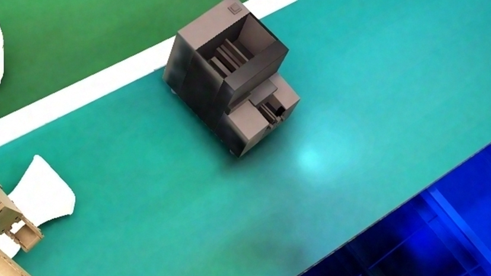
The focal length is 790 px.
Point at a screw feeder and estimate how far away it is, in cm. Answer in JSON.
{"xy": [242, 70], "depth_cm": 116.6}
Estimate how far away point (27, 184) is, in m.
1.125
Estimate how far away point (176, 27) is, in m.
1.380
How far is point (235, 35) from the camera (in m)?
1.252
